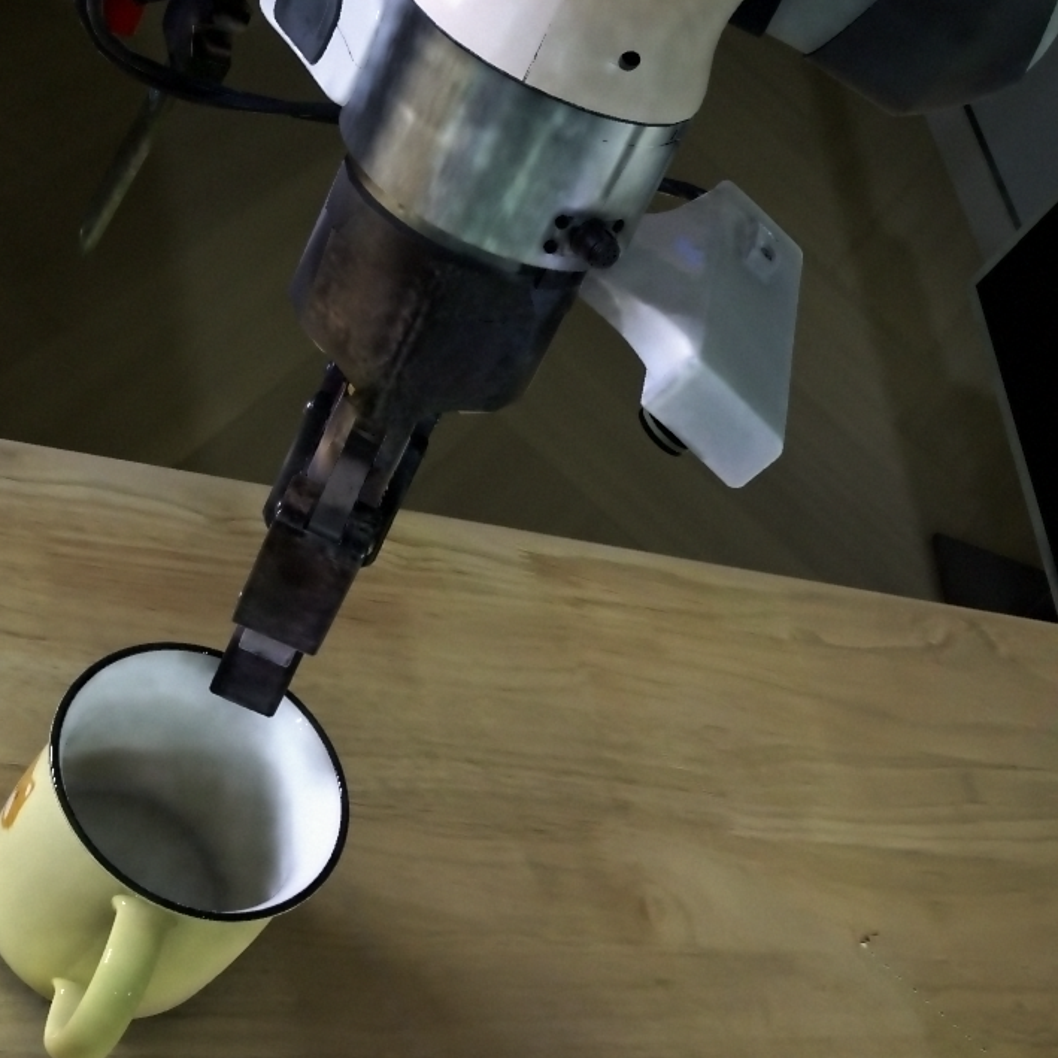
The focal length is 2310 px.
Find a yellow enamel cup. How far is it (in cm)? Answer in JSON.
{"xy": [112, 869], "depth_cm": 65.7}
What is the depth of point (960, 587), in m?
2.285
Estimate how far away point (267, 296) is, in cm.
200.6
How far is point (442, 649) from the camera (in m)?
0.897
